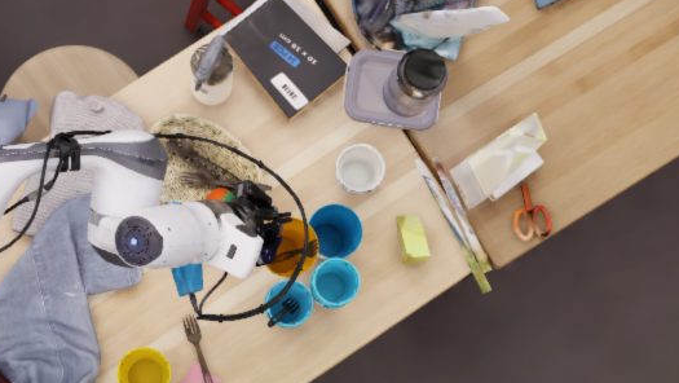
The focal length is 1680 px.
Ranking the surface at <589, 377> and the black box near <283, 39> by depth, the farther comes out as the surface at <589, 377>.
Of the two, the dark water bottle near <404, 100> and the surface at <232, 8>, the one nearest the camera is the dark water bottle near <404, 100>.
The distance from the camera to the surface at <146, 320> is 2.83 m.
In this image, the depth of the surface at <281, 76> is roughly 2.85 m.
